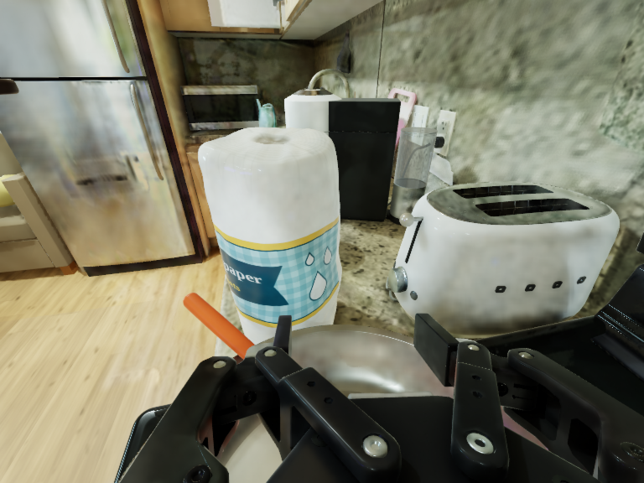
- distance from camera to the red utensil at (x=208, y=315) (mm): 274
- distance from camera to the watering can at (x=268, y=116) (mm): 1764
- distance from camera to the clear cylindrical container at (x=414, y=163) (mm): 646
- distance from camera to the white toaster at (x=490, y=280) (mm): 345
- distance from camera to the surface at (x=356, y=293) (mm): 505
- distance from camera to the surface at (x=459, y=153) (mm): 700
